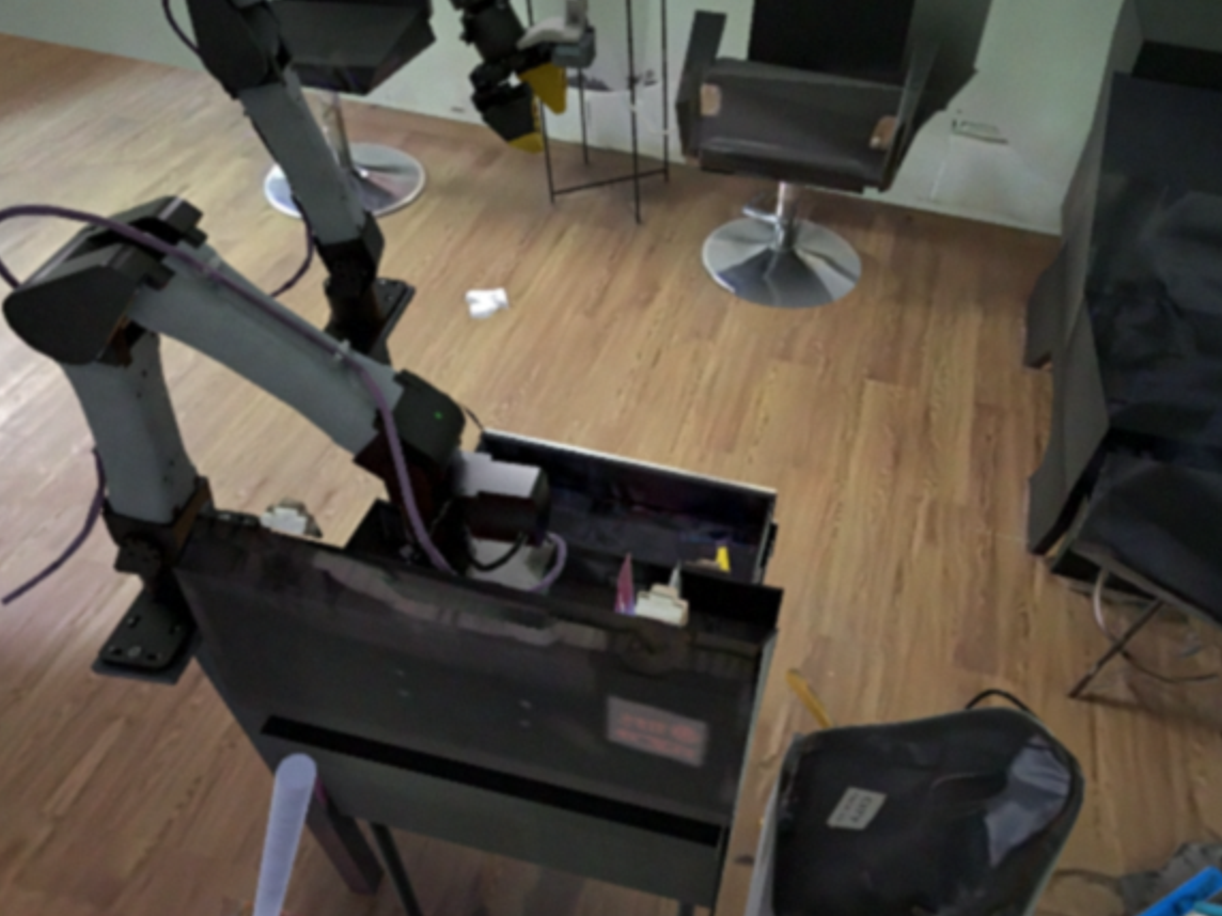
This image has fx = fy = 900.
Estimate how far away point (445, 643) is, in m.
0.658
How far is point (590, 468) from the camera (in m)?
1.147
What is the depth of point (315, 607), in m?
0.663
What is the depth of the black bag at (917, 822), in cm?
110.4
